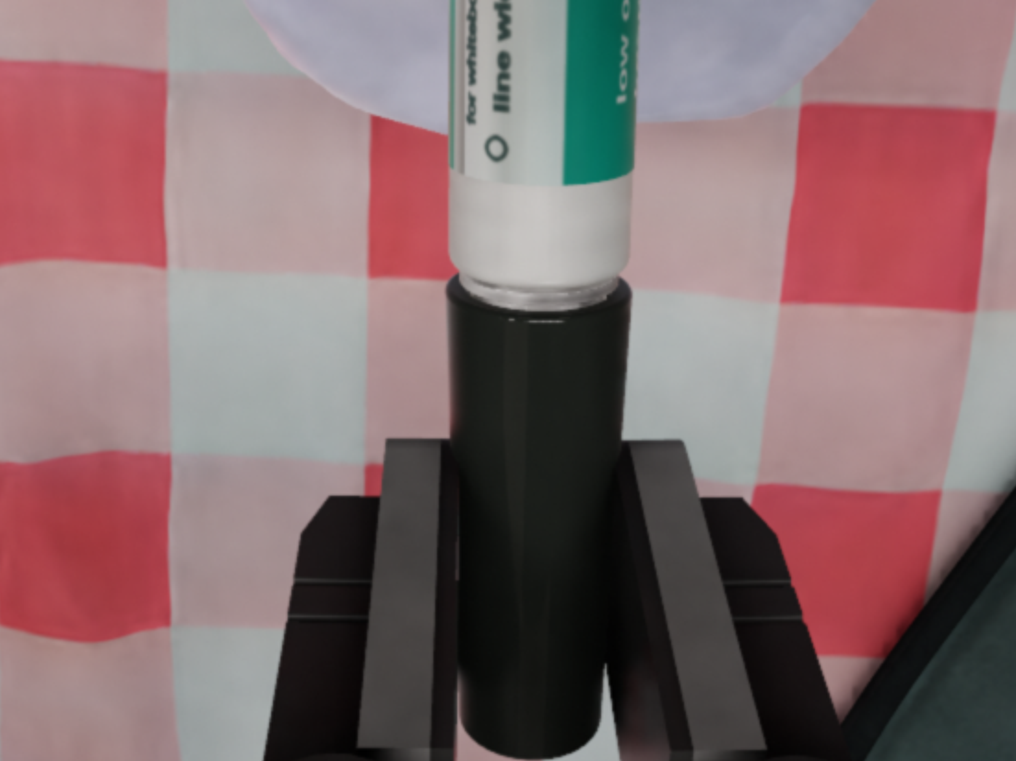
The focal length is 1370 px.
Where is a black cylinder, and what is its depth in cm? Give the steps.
Pixel: (517, 505)
Edge pixels: (459, 516), (612, 519)
Size in pixels = sqrt((612 - 459)^2 + (519 - 516)^2) = 153 px
Physical size ≈ 1.3 cm
Depth = focal length * physical size / size in pixels = 1370 * 1.3 / 153 = 11.6 cm
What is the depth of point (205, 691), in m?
0.304
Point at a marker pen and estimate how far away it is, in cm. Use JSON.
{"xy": [552, 80], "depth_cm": 10.8}
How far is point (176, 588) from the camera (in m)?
0.297
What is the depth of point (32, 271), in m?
0.278
